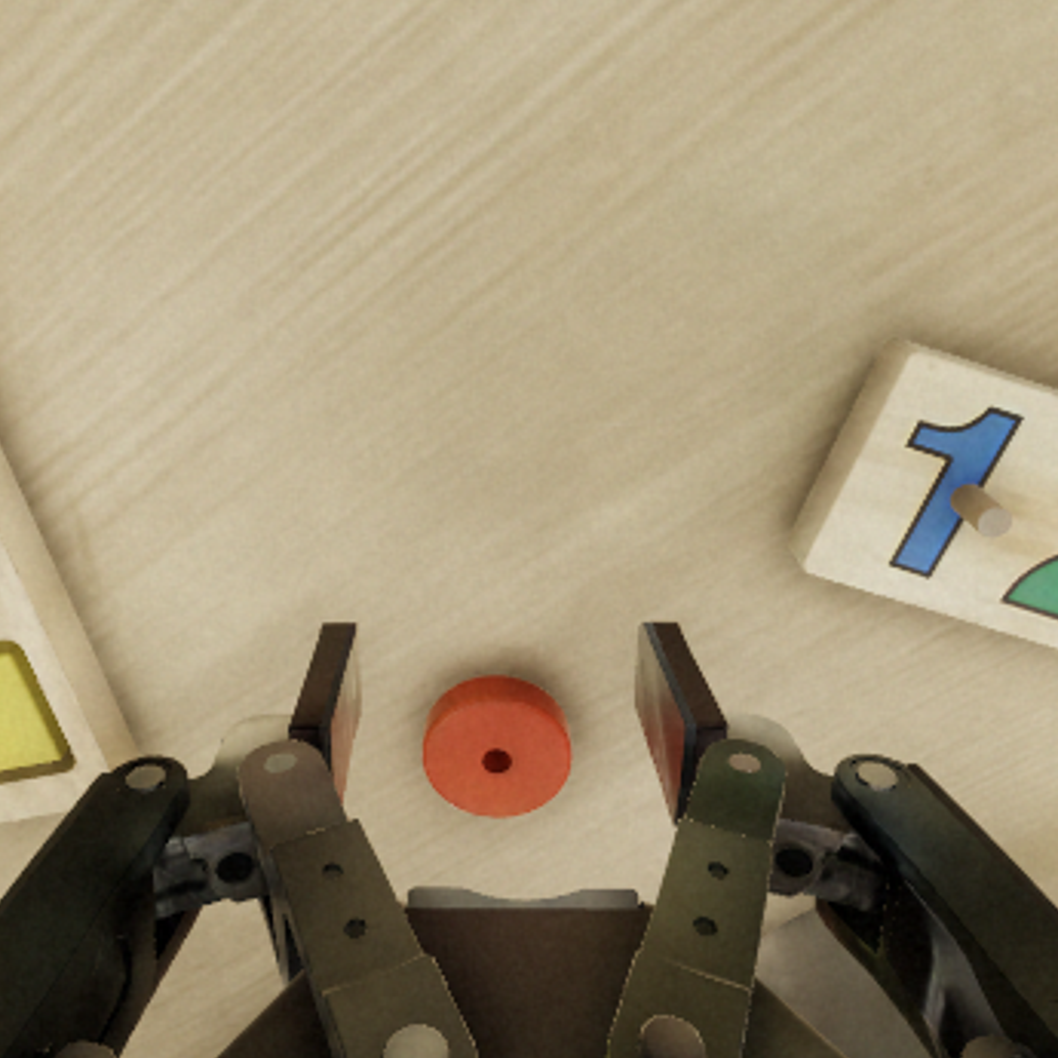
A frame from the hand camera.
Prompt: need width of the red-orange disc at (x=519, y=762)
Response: Probably around 1.4 in.

